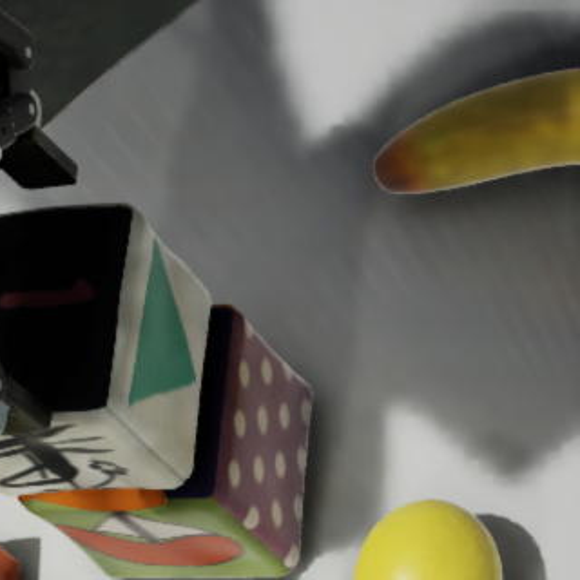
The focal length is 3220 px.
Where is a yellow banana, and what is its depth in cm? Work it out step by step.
Pixel: (537, 129)
Edges: (471, 94), (487, 181)
Apparent size = √((487 - 471)² + (181 - 94)²) = 88 px
True size ≈ 3.3 cm
Distance = focal length · true size / apparent size = 3220 · 3.3 / 88 = 120.8 cm
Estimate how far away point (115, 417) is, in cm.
107.7
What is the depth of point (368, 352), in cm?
122.2
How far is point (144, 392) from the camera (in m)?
1.094
